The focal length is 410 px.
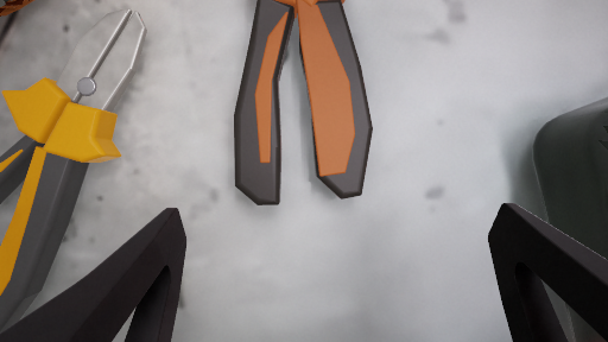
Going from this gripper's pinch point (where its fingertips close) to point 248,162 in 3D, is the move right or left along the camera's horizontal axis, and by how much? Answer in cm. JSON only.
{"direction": "left", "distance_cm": 3.0}

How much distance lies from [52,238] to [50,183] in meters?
0.023

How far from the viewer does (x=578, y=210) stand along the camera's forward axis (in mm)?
151

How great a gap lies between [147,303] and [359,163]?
93 mm

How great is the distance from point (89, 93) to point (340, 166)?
0.340 ft

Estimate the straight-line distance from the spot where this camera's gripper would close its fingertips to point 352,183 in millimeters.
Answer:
52

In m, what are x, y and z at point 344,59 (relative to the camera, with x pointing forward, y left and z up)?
(0.159, -0.016, 0.044)

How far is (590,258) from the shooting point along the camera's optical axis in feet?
0.254

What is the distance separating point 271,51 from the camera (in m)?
0.158

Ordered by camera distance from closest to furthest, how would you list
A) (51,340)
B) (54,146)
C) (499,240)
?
1. (51,340)
2. (499,240)
3. (54,146)

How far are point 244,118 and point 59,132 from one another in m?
0.071

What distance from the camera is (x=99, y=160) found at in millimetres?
167

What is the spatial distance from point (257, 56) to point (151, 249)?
0.311ft

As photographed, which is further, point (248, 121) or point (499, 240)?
point (248, 121)

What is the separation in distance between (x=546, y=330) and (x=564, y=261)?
22mm

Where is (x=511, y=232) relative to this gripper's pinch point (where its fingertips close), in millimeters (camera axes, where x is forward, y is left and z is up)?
(-10, -42, -1)

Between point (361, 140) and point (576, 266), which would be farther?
point (361, 140)

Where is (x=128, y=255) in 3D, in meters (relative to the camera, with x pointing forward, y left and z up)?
(0.083, 0.036, -0.017)

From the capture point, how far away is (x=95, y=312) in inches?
2.65

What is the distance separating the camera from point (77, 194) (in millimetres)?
171

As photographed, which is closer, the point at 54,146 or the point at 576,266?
the point at 576,266

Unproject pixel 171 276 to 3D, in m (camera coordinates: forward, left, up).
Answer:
(0.102, 0.033, -0.026)

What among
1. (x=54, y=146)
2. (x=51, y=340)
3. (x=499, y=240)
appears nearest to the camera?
(x=51, y=340)

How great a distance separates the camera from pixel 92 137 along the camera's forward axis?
6.22 inches

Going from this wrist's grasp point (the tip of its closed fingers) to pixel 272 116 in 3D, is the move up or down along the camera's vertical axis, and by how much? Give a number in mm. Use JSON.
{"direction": "up", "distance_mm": 35}

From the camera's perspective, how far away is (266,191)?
15.9cm

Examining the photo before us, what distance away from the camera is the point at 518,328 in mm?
97
